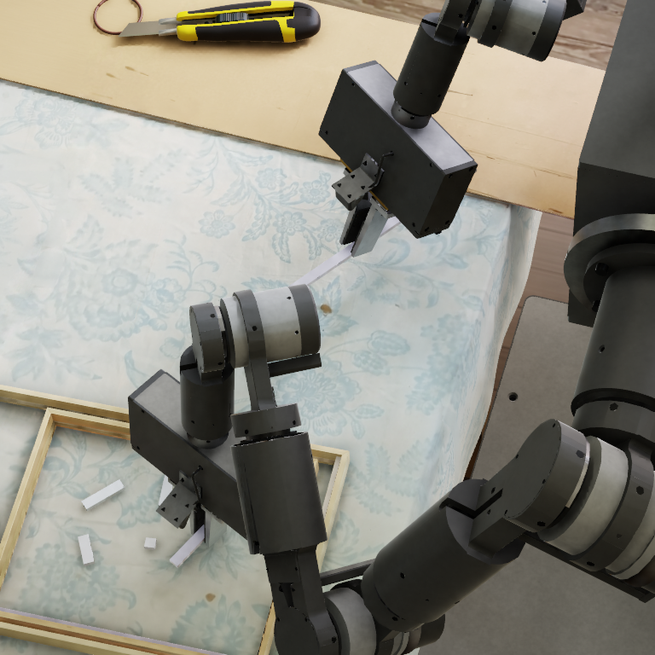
Judging by depth only, is the point at column 246, row 571 nearer to the viewer than the point at column 649, row 223?
(A) No
(B) Yes
(A) No
Find the distance between the white scrap near column 105, row 495 and the camera.
(A) 2.12 m
(B) 4.23 m
(C) 1.07 m
(A) 2.12 m
how far away is the point at column 470, row 111 from the camera in this shot
(A) 1.48 m
(B) 0.94 m
(C) 0.60 m
(D) 2.33 m
(D) 2.33 m
At what distance from the camera does the long white strip near column 332, row 261 appear?
(A) 1.09 m
(B) 2.16 m
(B) 2.16 m
Work out how far the point at column 629, row 499 is from the camera's viewpoint.
(A) 1.14 m
(B) 1.63 m
(C) 0.80 m
(B) 1.63 m
the depth at the point at column 73, row 642?
(A) 4.28 m
(B) 19.04 m
(C) 9.03 m
(D) 2.03 m
(D) 2.03 m
Which is further into the scene, the point at column 124, row 619 or the point at column 473, row 576?
(A) the point at column 124, row 619
(B) the point at column 473, row 576
(A) the point at column 124, row 619
How far does the white scrap near column 105, row 495 sit from the long white strip near column 332, row 261?
(A) 0.58 m
(B) 0.32 m
(B) 0.32 m
